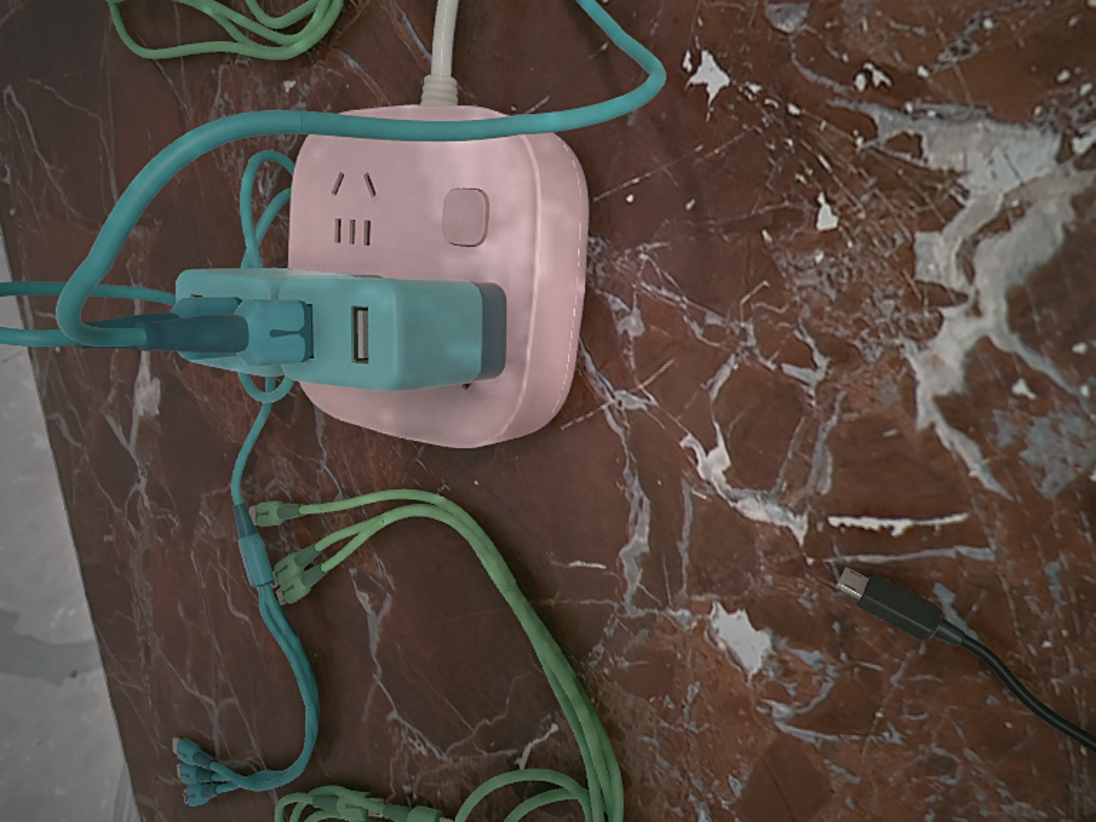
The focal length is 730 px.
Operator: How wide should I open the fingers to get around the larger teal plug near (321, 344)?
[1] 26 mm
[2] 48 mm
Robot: [1] 26 mm
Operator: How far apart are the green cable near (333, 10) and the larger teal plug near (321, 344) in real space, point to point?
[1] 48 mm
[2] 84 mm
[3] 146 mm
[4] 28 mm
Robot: [3] 146 mm
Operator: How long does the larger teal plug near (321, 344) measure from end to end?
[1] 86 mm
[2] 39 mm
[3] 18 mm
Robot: [1] 86 mm
